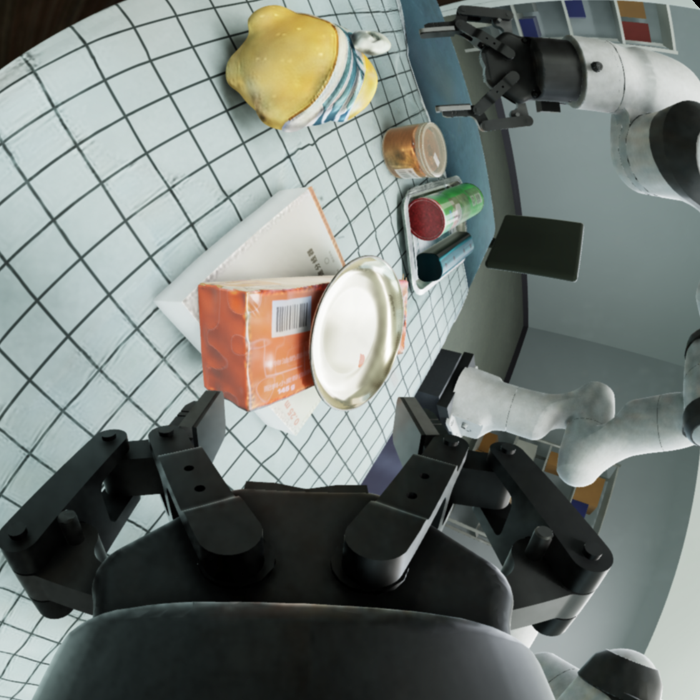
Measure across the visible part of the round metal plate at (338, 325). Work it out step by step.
Physical size ≈ 13.7 cm
Edge pixels: (336, 410), (375, 256)
Apparent size = √((375 - 336)² + (410 - 256)²) = 159 px
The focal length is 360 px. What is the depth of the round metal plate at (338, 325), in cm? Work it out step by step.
Distance from the camera = focal length · physical size / apparent size = 360 · 13.7 / 159 = 31.0 cm
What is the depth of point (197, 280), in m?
0.267
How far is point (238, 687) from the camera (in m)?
0.019
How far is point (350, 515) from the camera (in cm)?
7.7
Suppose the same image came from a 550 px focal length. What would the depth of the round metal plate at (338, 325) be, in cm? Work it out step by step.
Distance from the camera = focal length · physical size / apparent size = 550 · 13.7 / 159 = 47.4 cm
